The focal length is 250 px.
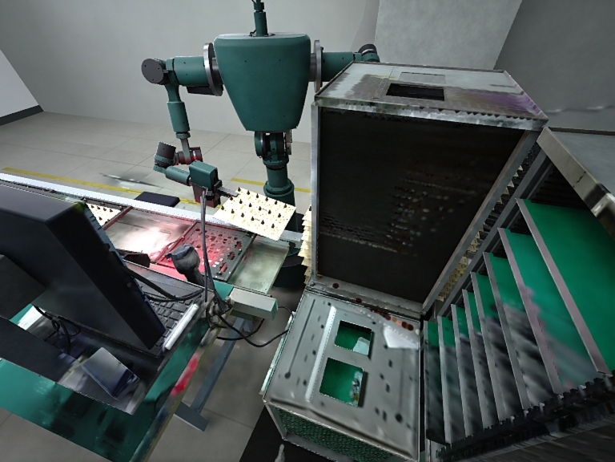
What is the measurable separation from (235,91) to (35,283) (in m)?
0.81

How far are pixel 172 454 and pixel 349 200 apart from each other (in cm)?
130.9

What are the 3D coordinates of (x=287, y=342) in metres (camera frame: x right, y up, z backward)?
(-0.054, -0.309, -0.700)

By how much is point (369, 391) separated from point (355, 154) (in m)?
0.56

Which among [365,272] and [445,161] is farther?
[365,272]

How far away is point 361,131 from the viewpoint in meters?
0.48

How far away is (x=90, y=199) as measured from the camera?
1.13 metres

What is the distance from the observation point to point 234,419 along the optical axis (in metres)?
1.16

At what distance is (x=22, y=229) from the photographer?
28.4 cm

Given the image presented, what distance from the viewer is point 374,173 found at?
53.1 centimetres

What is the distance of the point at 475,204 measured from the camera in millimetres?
501

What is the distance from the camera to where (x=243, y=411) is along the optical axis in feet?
3.87

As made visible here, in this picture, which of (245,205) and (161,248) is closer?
(245,205)

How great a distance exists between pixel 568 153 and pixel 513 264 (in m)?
0.16

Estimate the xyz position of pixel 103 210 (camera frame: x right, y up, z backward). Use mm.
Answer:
(-869, 87, -1080)

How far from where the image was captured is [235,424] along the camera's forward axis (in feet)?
3.75

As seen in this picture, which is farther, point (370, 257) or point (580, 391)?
point (370, 257)
